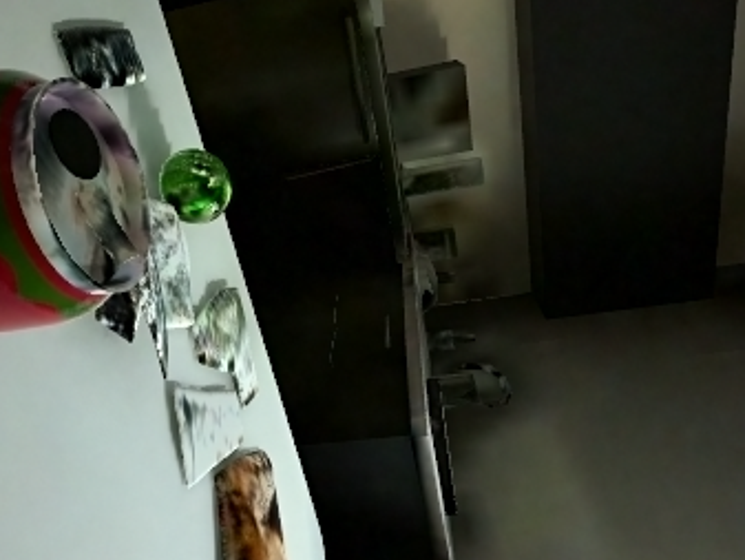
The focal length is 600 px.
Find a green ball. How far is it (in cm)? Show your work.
Location: (184, 182)
Opposite edges: (168, 159), (220, 212)
Apparent size = √((220 − 168)² + (212 − 159)²) = 74 px
Real size ≈ 5.8 cm
Depth = focal length × real size / apparent size = 600 × 5.8 / 74 = 47.0 cm
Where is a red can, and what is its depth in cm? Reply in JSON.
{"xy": [51, 193], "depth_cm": 14.1}
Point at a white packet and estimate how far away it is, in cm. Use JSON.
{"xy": [219, 437], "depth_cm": 52.2}
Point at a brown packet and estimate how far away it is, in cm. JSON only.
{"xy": [242, 532], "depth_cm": 50.9}
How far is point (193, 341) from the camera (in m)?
0.51
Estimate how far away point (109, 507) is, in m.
0.35
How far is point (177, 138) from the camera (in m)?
0.54
